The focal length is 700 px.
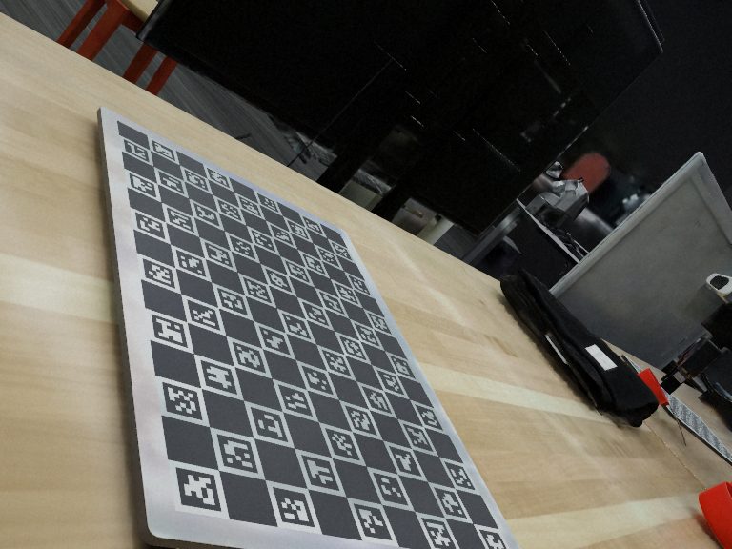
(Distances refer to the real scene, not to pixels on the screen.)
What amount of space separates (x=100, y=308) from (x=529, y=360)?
601mm

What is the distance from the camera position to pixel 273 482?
259 millimetres

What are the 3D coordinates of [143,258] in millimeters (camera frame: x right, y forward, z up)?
(-102, 322, 7)

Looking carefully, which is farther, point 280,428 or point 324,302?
point 324,302

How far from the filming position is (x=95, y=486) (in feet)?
0.71

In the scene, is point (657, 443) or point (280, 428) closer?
point (280, 428)

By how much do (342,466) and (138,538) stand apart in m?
0.10

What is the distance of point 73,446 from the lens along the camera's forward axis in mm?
223

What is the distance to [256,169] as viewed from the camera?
60.3 centimetres

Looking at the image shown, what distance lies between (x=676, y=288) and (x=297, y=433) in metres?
1.92

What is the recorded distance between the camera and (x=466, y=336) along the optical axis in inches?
26.87

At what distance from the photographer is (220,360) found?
11.75 inches

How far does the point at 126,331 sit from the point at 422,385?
0.639ft

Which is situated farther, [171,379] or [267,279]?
[267,279]

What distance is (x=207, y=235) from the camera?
0.38 meters

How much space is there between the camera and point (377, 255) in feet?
2.21

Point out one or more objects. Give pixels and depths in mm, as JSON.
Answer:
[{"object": "black folded cloth", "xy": [595, 370], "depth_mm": 891}, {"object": "checkered board", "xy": [257, 294], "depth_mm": 367}]

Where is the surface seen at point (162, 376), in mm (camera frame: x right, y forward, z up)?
(-77, 265, -39)
